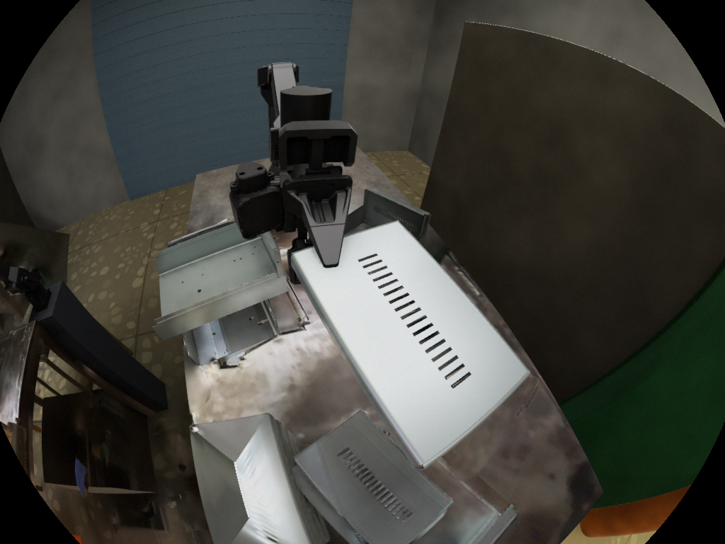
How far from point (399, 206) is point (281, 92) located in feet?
1.46

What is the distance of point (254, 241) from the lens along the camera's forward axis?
56.4 cm

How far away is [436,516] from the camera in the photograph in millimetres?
211

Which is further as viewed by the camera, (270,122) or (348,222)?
(348,222)

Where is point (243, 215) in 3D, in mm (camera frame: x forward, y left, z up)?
(239, 114, 54)

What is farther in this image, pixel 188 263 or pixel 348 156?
pixel 188 263

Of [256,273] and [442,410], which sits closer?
[442,410]

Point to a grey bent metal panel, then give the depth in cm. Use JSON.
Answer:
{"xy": [266, 269], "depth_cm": 51.1}

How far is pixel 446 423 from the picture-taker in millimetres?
132

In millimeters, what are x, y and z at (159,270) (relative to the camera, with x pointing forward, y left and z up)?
(466, 435, 4)

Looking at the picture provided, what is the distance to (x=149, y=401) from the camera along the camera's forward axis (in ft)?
2.75

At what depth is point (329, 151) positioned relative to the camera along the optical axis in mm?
217

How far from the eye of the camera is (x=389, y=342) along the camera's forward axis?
0.535ft

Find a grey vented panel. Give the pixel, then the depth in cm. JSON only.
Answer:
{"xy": [495, 370], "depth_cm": 15.6}

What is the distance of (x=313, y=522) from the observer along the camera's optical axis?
0.22 metres

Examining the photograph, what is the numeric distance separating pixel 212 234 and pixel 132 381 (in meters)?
0.82

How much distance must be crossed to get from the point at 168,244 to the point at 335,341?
0.51m

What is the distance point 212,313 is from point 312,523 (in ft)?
1.16

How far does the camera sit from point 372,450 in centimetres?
26.7
